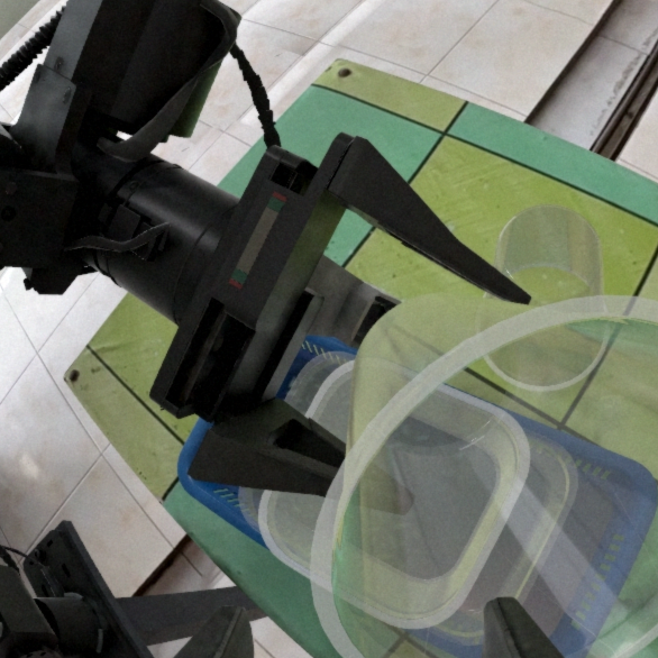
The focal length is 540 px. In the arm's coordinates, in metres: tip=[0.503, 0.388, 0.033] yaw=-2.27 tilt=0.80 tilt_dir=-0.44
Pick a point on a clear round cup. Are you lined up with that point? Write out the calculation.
Clear round cup: at (600, 418)
Where the gripper would land if lowered straight down: (419, 590)
Error right in the picture ≈ 0.060 m
Error up in the picture ≈ 0.049 m
Picture right, in the arm's axes = (cos(yaw), sin(yaw)) = (cos(-2.27), sin(-2.27)) = (-0.644, -0.765)
Picture up, in the arm's axes = (-sin(yaw), cos(yaw)) = (0.765, -0.644)
Move = error right · picture right + error up · picture up = 0.060 · (-0.644, -0.765) + 0.049 · (0.765, -0.644) = (-0.001, -0.077) m
Target = tip + move = (0.503, 0.388) + (-0.001, -0.077) = (0.502, 0.311) m
Length of the move = √((-0.001)² + (-0.077)²) = 0.077 m
Lined up (within 0.02 m)? 0.077 ≥ 0.02, so no
